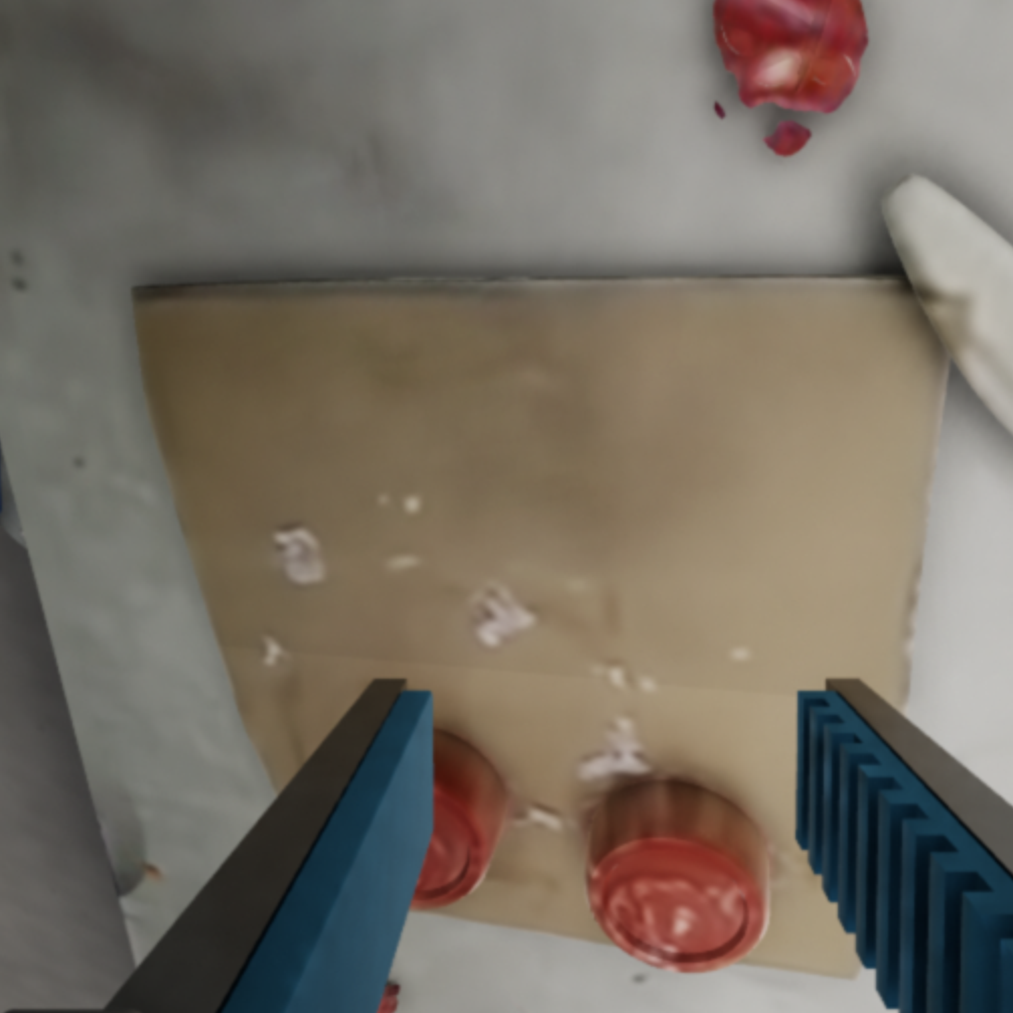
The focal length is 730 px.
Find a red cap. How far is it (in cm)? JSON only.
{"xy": [653, 889], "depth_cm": 15.5}
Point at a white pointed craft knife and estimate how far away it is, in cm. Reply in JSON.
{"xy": [973, 282], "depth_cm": 10.3}
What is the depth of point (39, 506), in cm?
17.4
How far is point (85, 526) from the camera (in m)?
0.174
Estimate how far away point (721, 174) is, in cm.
11.5
